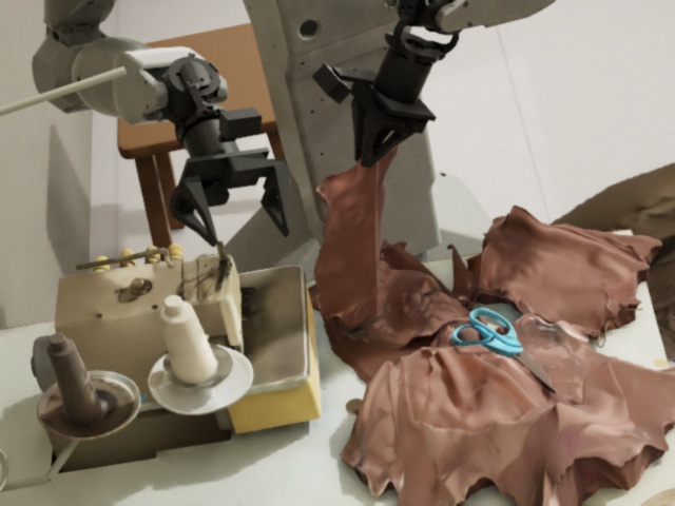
Seen from the camera, the point at (505, 221) lies at a depth of eight feet.
The camera sees the thread stand at (180, 397) at a depth of seven feet.
The difference in camera distance, the point at (271, 235) minus the white thread cone at (188, 368), is three feet.
The estimated depth of the blue scissors at (513, 349) from the camera is seven feet.
Looking through the camera, the dark thread cone at (81, 386) is about six feet away.
The distance between the lens and the point at (258, 295) is eight feet.
